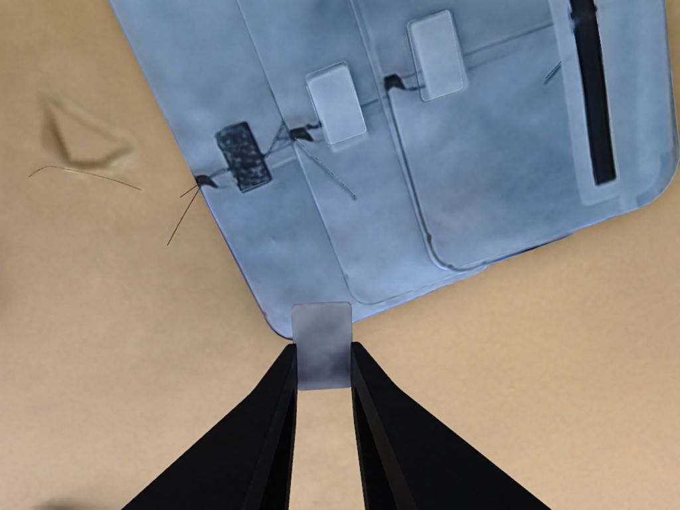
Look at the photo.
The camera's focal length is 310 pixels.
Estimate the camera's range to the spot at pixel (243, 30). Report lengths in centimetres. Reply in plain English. The spot at pixel (243, 30) appears at a camera distance of 13.6 centimetres.
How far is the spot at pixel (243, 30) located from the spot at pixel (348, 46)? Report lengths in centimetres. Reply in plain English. The spot at pixel (243, 30) and the spot at pixel (348, 46) are 4.6 centimetres apart.
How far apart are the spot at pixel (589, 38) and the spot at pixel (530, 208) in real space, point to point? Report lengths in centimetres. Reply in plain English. Measured in 3D, the distance from the spot at pixel (589, 38) to the spot at pixel (530, 208) is 7.7 centimetres.
